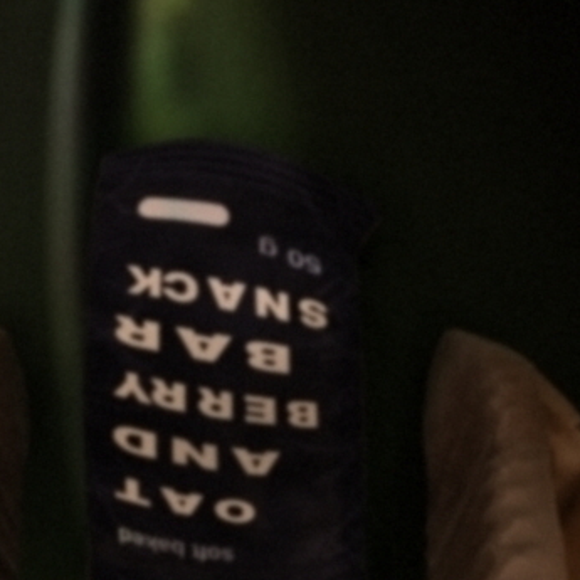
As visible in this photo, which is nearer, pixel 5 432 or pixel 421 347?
pixel 5 432

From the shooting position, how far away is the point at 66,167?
10.4 cm

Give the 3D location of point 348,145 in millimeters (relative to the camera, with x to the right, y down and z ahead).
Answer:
(16, -37, 112)

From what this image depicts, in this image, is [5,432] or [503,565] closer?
[503,565]

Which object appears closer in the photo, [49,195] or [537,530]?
[537,530]

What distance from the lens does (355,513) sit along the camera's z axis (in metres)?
0.090

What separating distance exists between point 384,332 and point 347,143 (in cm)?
4.9

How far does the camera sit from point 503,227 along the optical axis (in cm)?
11.3

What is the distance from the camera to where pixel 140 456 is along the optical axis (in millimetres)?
86

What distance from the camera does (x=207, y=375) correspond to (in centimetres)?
8.9

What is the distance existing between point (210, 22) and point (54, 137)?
5.6 cm

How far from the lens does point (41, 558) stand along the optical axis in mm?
94

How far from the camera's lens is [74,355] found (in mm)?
100

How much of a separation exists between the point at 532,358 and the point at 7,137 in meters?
0.157

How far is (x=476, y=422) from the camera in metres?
0.064

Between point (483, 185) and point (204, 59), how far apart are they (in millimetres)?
85

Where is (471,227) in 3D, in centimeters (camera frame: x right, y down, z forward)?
(4.8, -1.5, 11.3)
